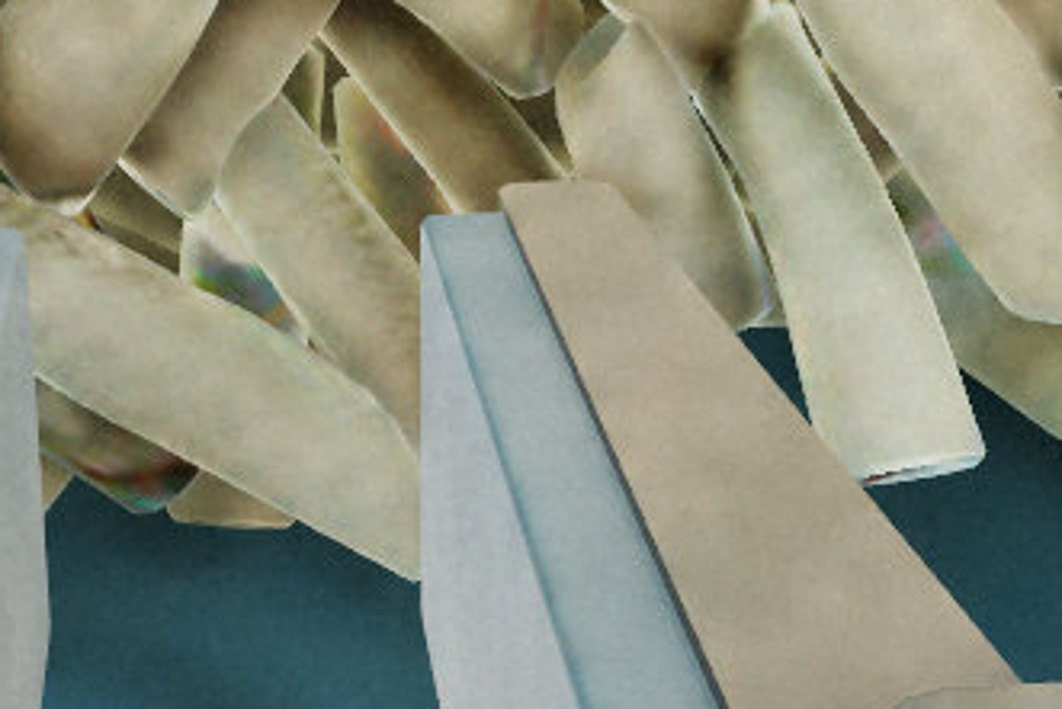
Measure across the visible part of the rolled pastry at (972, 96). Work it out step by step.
Real span ≈ 1.1 cm
Edge pixels: (895, 151), (1031, 54)
Span in the image = √((1031 - 895)² + (151 - 54)²) = 167 px
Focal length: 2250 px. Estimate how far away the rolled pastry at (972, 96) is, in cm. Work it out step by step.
Depth = focal length × real span / span in the image = 2250 × 1.1 / 167 = 14.8 cm
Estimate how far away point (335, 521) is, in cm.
16.1
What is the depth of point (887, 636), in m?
0.051
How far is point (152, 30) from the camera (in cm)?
16.2
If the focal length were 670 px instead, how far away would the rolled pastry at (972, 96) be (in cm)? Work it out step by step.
Depth = focal length × real span / span in the image = 670 × 1.1 / 167 = 4.4 cm
